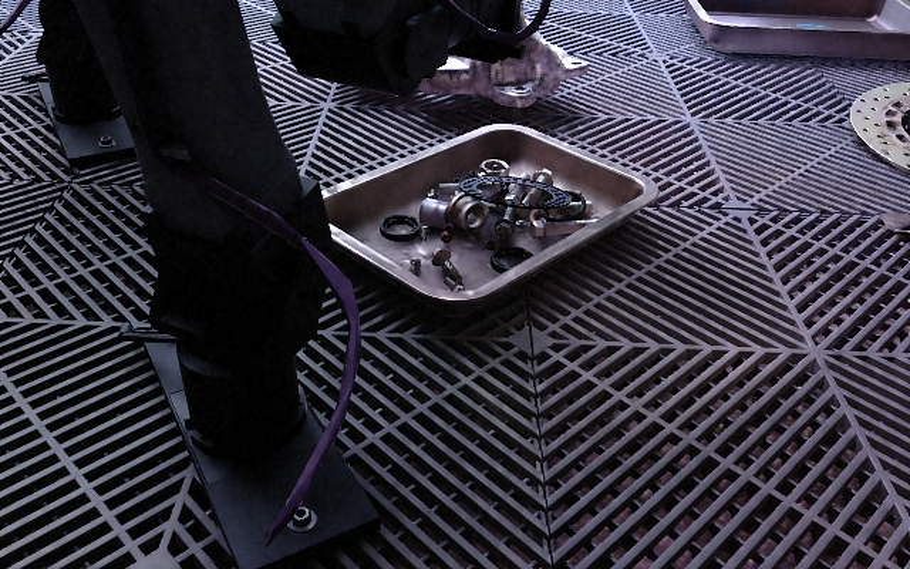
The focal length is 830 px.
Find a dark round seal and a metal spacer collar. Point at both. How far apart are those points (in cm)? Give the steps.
Dark round seal: at (387, 221), depth ≈ 68.6 cm
Metal spacer collar: at (464, 216), depth ≈ 66.4 cm
Difference across the image ≈ 6.3 cm
Depth difference = 68.6 - 66.4 = 2.2 cm
Distance = √(difference across the image² + depth difference²) = √(6.3² + 2.2²) = 6.7 cm
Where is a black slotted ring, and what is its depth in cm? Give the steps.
Position in the image: (558, 194)
Opposite edges: (457, 185), (571, 199)
Apparent size = √((571 - 457)² + (199 - 185)²) = 115 px
True size ≈ 9.5 cm
Distance from the camera = focal length × true size / apparent size = 830 × 9.5 / 115 = 68.6 cm
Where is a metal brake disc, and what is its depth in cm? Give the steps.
Position in the image: (875, 123)
Opposite edges: (852, 128), (902, 128)
Apparent size = 902 - 852 = 50 px
True size ≈ 5.3 cm
Distance from the camera = focal length × true size / apparent size = 830 × 5.3 / 50 = 88.0 cm
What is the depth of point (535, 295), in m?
0.62
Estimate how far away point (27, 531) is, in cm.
43.4
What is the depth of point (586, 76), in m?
1.00
